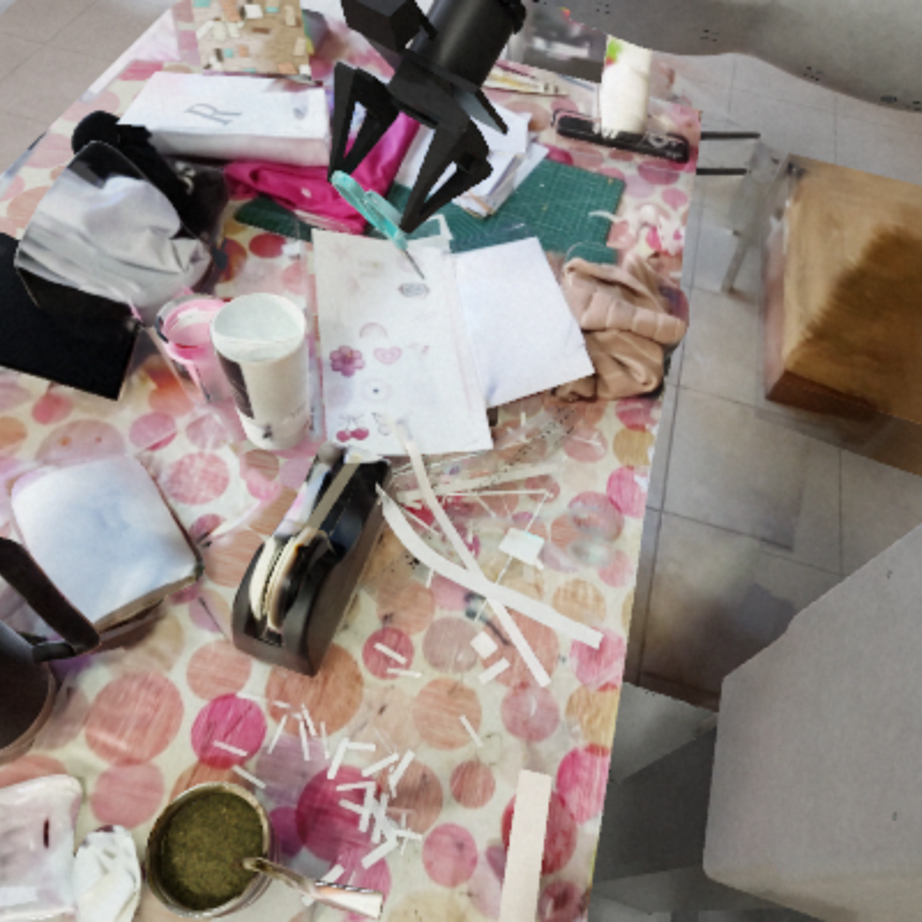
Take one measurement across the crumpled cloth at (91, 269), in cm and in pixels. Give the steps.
Actual size ≈ 19.0 cm
Edges: (48, 313), (165, 196)
Size in the image = sqrt((165 - 48)^2 + (313 - 196)^2) = 165 px
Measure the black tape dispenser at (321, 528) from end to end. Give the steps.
Actual size ≈ 20.5 cm
Edges: (264, 661), (357, 447)
Size in the image = sqrt((357 - 264)^2 + (661 - 447)^2) = 233 px
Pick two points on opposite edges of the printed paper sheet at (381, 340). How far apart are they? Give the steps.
Actual size ≈ 16.9 cm
Edges: (320, 345), (470, 334)
Size in the image = sqrt((470 - 320)^2 + (345 - 334)^2) = 150 px
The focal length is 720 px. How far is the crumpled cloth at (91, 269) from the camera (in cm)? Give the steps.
Distance from the camera = focal length * actual size / size in the image = 720 * 19.0 / 165 = 82.9 cm
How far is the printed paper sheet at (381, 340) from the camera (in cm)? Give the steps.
Distance from the camera = focal length * actual size / size in the image = 720 * 16.9 / 150 = 81.1 cm
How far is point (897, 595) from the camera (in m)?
0.41
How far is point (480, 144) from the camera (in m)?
0.49
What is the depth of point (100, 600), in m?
0.62
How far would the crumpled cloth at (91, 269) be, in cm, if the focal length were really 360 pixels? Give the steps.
Distance from the camera = focal length * actual size / size in the image = 360 * 19.0 / 165 = 41.5 cm
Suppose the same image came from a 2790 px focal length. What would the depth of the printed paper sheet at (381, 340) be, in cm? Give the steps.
Distance from the camera = focal length * actual size / size in the image = 2790 * 16.9 / 150 = 314.3 cm
